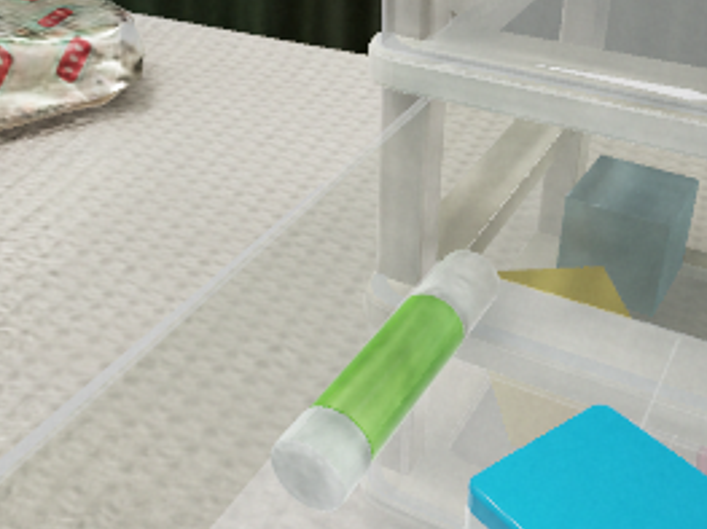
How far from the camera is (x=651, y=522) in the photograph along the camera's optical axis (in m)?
0.150

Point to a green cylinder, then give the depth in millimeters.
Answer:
(356, 409), 178 millimeters

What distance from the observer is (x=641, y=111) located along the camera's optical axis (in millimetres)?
176

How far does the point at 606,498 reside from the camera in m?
0.154

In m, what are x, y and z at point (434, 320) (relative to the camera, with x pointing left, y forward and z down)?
(-0.016, 0.200, 0.011)

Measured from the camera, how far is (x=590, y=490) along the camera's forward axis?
15.5 cm

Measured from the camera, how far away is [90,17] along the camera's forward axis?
46.2 cm

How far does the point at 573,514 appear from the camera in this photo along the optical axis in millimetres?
151

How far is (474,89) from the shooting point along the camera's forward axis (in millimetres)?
189

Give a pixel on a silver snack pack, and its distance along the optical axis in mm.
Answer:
(68, 49), 448 mm

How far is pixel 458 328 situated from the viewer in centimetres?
20.4
